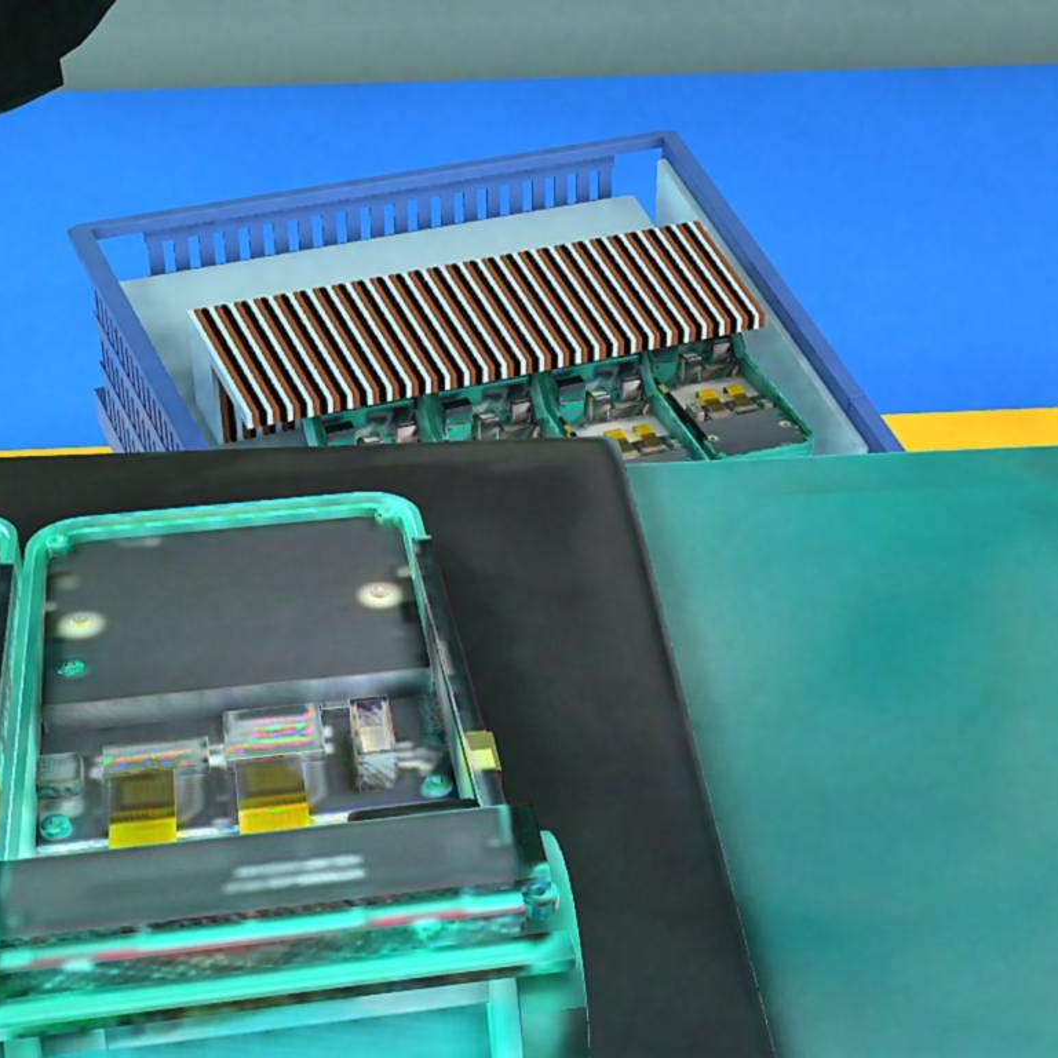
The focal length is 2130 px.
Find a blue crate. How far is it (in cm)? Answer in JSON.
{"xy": [320, 346], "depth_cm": 138.3}
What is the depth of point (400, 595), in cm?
38.3
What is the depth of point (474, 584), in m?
0.415
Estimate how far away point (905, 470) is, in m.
0.465
